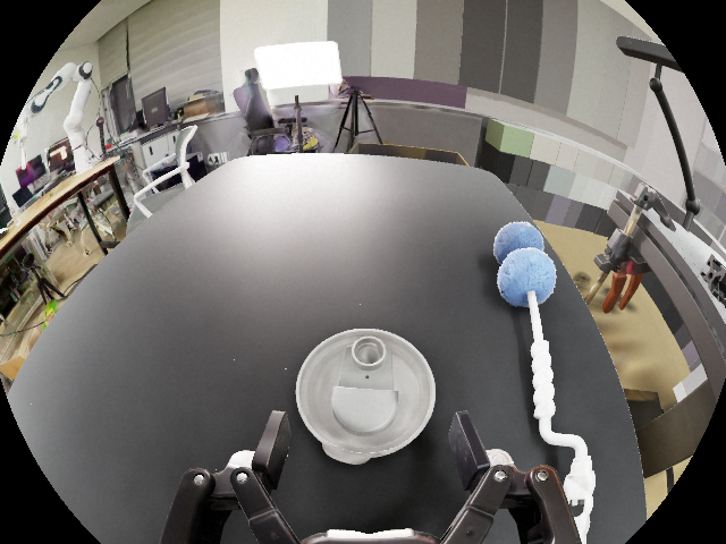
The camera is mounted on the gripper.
- distance the flask lid @ x=364, y=382 to the surface at x=324, y=455: 0.05 m.
- the flask lid @ x=364, y=382 range from camera: 0.16 m.
- depth to the stick @ x=525, y=277: 0.19 m.
